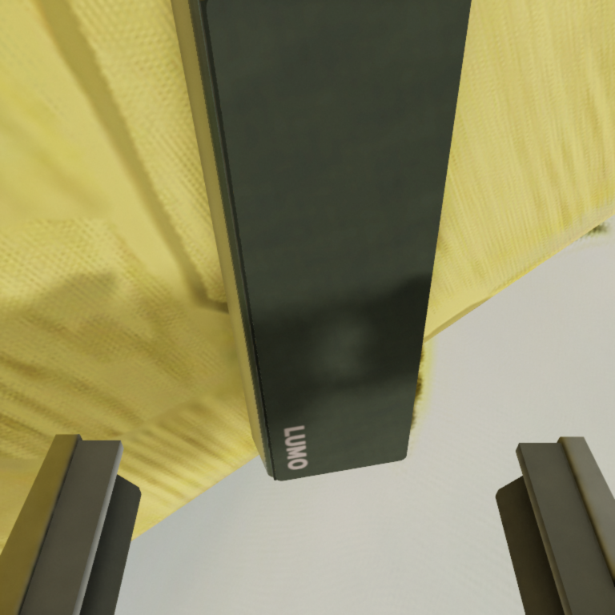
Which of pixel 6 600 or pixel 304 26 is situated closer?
pixel 6 600

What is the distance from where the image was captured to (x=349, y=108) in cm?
11.5

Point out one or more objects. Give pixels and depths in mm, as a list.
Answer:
- black rectangular box (325,219): 132 mm

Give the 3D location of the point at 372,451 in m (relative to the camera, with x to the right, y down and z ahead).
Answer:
(0.023, 0.051, 0.203)

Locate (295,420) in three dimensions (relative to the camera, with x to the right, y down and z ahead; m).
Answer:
(-0.004, 0.036, 0.183)

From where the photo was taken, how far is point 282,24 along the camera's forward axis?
10.2cm

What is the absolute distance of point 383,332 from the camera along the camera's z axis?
162 millimetres

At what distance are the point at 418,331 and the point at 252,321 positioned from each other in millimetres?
48

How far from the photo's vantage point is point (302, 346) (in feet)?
0.526

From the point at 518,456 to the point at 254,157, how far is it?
7.7cm

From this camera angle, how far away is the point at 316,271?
0.143 metres

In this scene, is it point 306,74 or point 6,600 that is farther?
point 306,74

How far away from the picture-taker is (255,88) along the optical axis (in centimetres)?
10.9

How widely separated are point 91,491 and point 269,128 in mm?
75

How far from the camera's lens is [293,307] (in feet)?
0.491

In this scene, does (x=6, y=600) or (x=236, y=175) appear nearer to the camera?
(x=6, y=600)

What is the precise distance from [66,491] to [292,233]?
0.071m

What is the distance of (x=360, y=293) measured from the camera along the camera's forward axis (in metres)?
0.150
